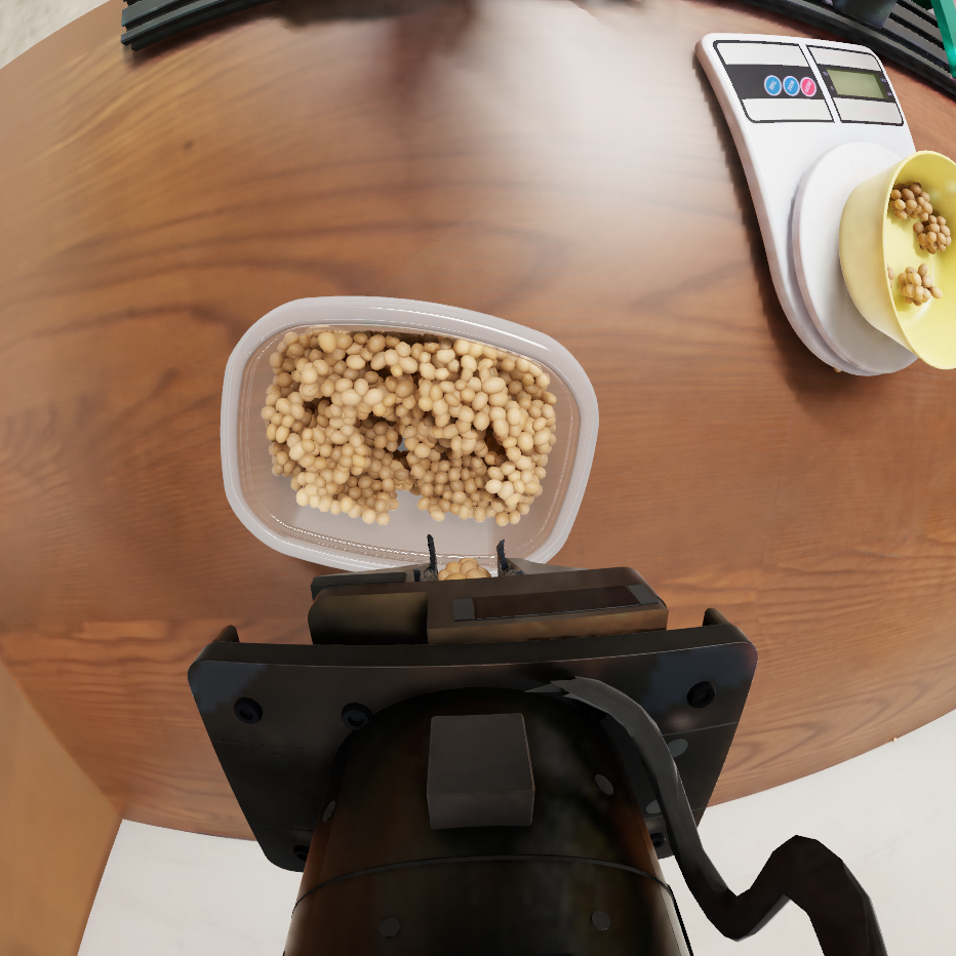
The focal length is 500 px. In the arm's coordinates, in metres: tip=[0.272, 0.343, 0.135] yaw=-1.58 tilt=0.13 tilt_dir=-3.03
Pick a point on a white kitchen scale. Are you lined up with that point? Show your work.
White kitchen scale: at (830, 142)
Spot straight below the gripper: (462, 485)
Offset right in the image ≈ 0.212 m
Offset up in the image ≈ 0.215 m
Image right, in the arm's axes = (cos(yaw), sin(yaw)) = (cos(-1.58), sin(-1.58)) = (-0.009, -1.000)
Image up, in the arm's axes = (-sin(yaw), cos(yaw)) = (1.000, -0.009)
Move = offset right × image right + offset up × image up = 0.212 × (-0.009, -1.000) + 0.215 × (1.000, -0.009) = (0.213, -0.214) m
New position = tip + move = (0.272, 0.343) + (0.213, -0.214) = (0.485, 0.129) m
Distance to move = √(0.213² + (-0.214)²) = 0.302 m
Lined up (within 0.02 m)? 0.302 ≥ 0.02, so no
